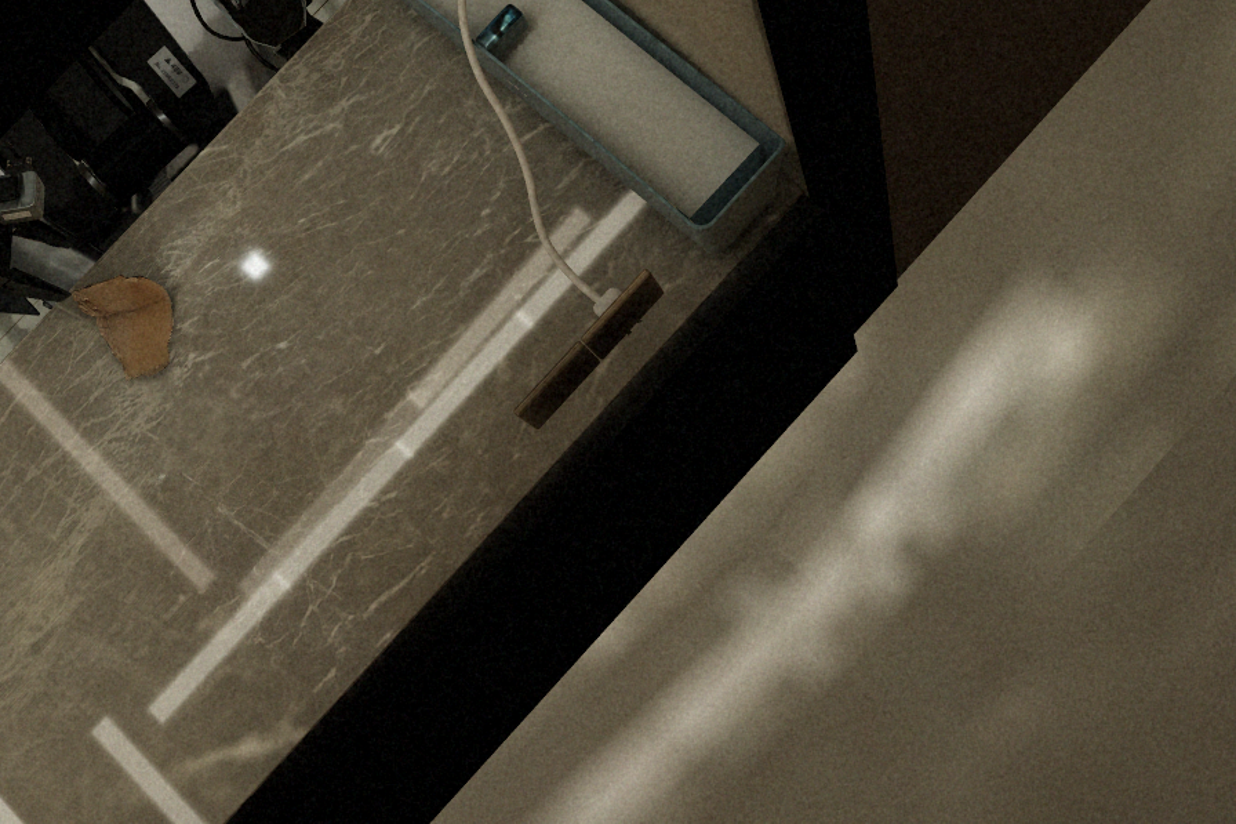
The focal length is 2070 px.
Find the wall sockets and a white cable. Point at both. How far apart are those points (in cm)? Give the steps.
Wall sockets: at (633, 302), depth ≈ 185.0 cm
White cable: at (509, 129), depth ≈ 195.7 cm
Gap across the image ≈ 19.6 cm
Depth gap = 195.7 − 185.0 = 10.7 cm
Straight-line distance = √(gap across the image² + depth gap²) = √(19.6² + 10.7²) = 22.3 cm
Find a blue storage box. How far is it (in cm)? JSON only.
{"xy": [746, 203], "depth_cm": 195.5}
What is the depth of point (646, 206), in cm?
208.5
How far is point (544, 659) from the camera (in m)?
2.610
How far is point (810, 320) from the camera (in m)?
2.432
